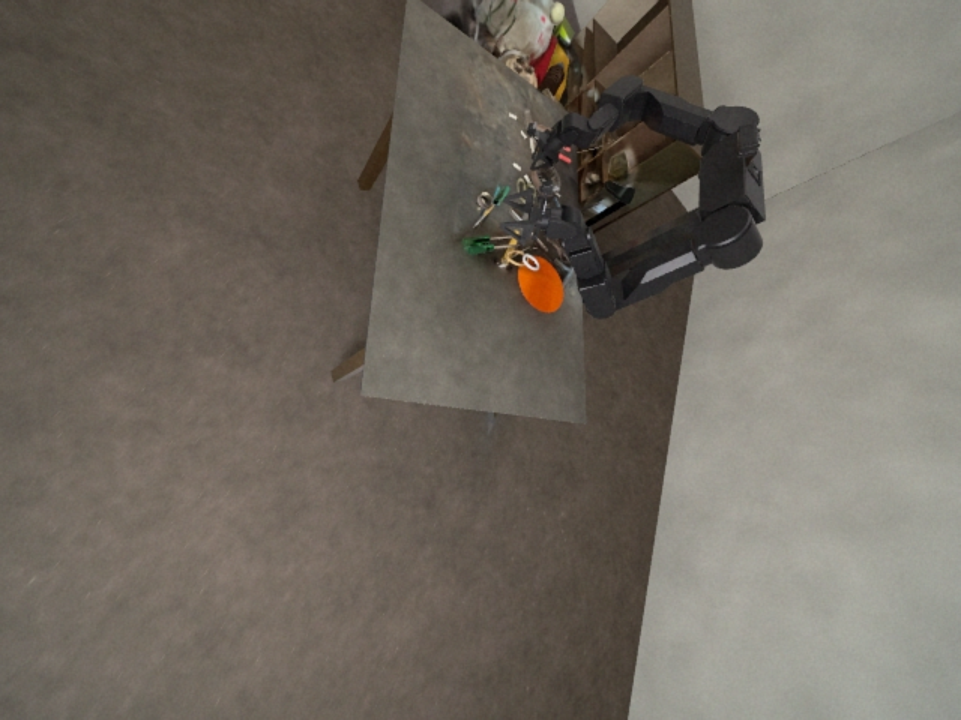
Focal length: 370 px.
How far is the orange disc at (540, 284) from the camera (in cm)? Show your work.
Real size ≈ 16.2 cm
Opposite edges: (531, 268), (556, 310)
Size in pixels = √((556 - 531)² + (310 - 268)²) = 49 px
Distance from the camera = focal length · real size / size in pixels = 370 · 16.2 / 49 = 122.3 cm
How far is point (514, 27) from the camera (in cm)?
205.6
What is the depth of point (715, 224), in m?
0.948
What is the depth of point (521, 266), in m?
1.213
